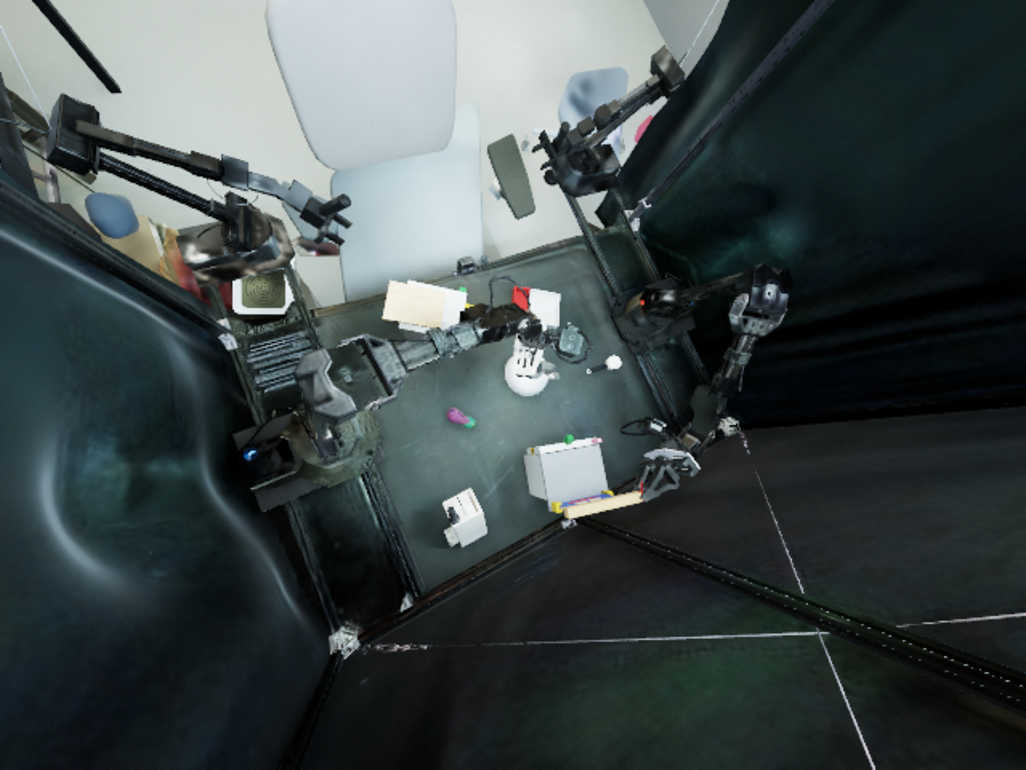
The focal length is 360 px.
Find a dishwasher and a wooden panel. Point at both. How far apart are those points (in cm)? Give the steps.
Dishwasher: at (569, 467), depth ~ 83.2 cm
Wooden panel: at (396, 310), depth ~ 78.0 cm
Offset across the image ~ 52.4 cm
Depth offset = 83.2 - 78.0 = 5.2 cm
Distance = sqrt(offset across the image**2 + depth offset**2) = sqrt(52.4**2 + 5.2**2) = 52.7 cm
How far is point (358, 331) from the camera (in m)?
0.925
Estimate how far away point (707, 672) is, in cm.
37.0
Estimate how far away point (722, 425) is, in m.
1.142
